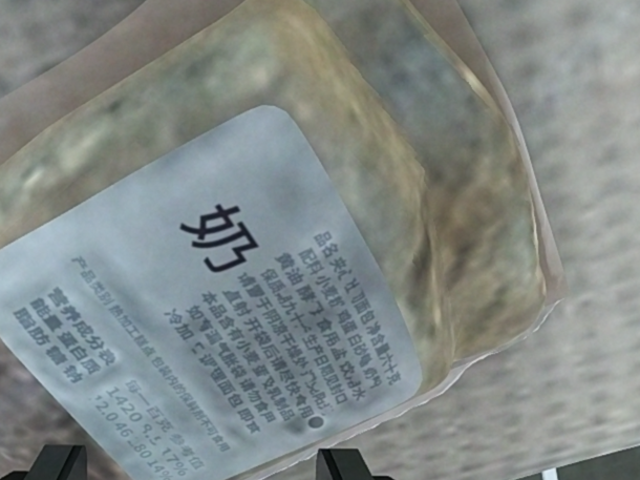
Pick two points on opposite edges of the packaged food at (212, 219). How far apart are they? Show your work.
Physical size ≈ 9.4 cm
Edges: (86, 46), (365, 430)
Size in pixels = √((365 − 86)² + (430 − 46)²) = 475 px
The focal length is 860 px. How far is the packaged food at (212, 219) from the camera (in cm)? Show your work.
Depth = focal length × physical size ÷ size in pixels = 860 × 9.4 ÷ 475 = 17.0 cm
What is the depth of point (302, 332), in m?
0.163
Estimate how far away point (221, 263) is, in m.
0.153
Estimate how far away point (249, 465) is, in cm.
18.5
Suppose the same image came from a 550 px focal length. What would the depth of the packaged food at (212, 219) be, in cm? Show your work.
Depth = focal length × physical size ÷ size in pixels = 550 × 9.4 ÷ 475 = 10.9 cm
